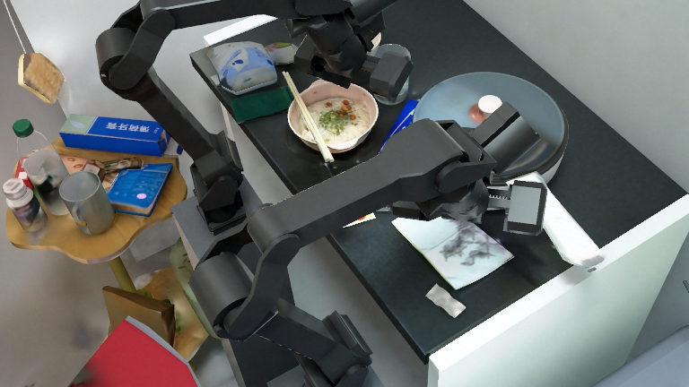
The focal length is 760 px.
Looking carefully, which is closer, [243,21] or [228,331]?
[228,331]

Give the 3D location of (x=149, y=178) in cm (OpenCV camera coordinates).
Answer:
(-39.0, -3.0, 151.8)

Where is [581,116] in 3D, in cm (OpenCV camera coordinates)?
(42.9, -13.9, 137.4)

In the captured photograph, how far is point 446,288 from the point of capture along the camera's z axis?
116.2 centimetres

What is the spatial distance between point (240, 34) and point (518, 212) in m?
0.882

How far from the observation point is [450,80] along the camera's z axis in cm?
128.5

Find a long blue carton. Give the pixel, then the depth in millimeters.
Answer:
[109, 135], 1566 millimeters

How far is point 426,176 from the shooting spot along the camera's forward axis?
74.8 centimetres

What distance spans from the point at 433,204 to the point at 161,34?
1.349 ft

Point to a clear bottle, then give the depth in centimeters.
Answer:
[44,166], 138.8 centimeters

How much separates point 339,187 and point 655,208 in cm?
70.9

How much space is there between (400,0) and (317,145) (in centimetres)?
49.2

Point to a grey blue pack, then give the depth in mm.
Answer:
(247, 63), 1434 mm

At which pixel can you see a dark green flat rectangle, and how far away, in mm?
[282, 94], 1454 mm

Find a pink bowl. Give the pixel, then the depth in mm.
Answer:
[322, 86], 1392 mm

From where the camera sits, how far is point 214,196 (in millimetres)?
1176

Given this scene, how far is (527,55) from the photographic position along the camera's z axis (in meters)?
1.488

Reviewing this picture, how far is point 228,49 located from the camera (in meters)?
1.460

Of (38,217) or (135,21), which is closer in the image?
(135,21)

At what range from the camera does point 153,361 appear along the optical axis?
57.28 inches

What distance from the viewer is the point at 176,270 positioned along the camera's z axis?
1734 millimetres

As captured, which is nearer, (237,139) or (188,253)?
(188,253)
